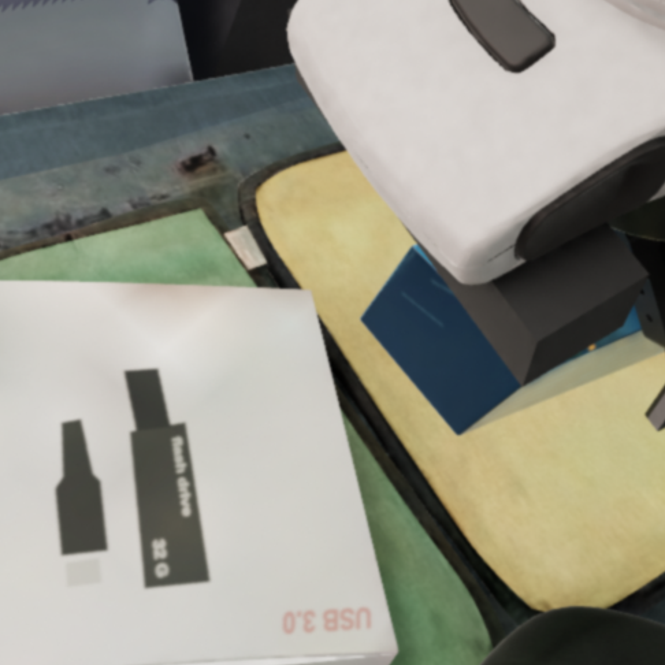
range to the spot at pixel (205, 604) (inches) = 16.1
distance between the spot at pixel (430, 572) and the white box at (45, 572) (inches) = 7.1
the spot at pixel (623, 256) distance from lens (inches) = 8.4
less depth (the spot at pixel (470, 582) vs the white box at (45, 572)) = white box at (45, 572)
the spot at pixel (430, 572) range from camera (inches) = 19.6
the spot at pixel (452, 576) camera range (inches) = 19.7
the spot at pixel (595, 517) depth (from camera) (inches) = 21.6
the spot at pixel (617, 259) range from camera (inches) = 8.4
